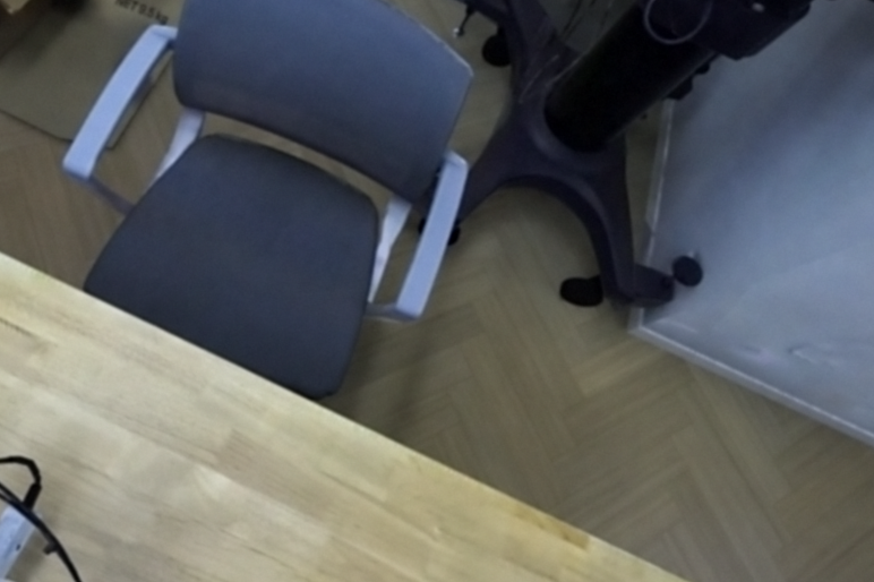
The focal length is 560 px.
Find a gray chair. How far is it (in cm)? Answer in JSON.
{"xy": [204, 260], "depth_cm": 100.6}
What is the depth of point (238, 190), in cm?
107.6
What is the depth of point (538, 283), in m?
1.669
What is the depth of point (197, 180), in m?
1.063
